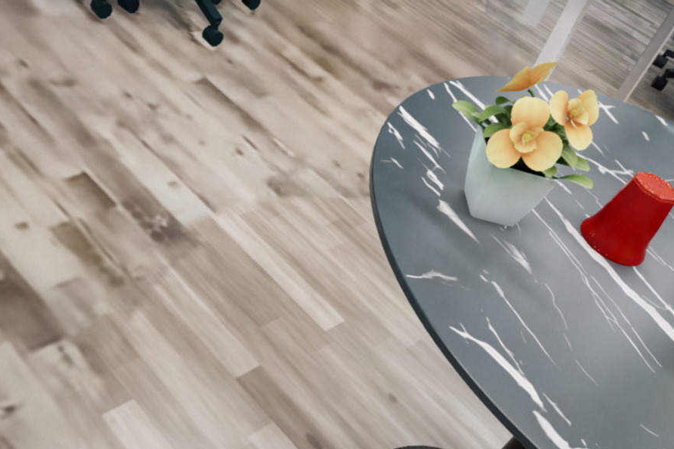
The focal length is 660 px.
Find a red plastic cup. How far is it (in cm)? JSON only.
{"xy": [630, 212], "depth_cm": 66.3}
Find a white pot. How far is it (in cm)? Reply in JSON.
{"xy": [512, 177], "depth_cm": 61.9}
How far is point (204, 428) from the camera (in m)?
1.234
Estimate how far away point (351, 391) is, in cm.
140.0
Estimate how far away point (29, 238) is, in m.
1.426
